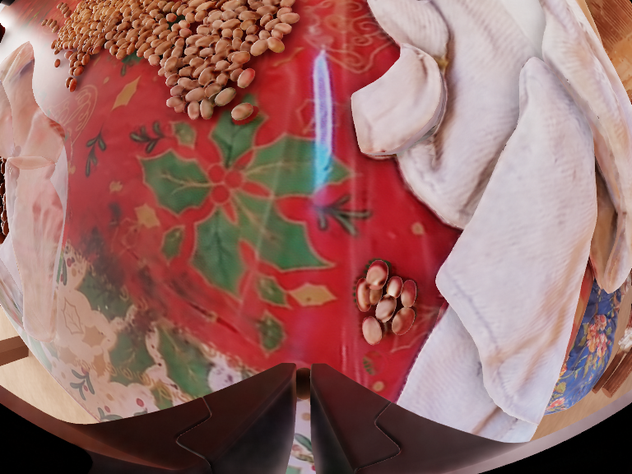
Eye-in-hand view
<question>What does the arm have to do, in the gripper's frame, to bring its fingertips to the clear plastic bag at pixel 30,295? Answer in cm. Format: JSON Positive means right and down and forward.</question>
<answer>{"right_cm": -15.4, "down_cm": -0.9, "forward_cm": 1.9}</answer>
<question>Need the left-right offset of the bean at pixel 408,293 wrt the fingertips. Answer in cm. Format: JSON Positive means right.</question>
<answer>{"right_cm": 3.8}</answer>
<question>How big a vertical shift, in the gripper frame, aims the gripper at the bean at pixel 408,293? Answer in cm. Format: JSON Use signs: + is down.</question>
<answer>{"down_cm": -2.1}</answer>
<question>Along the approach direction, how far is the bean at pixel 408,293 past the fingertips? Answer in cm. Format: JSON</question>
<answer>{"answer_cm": 2.5}</answer>
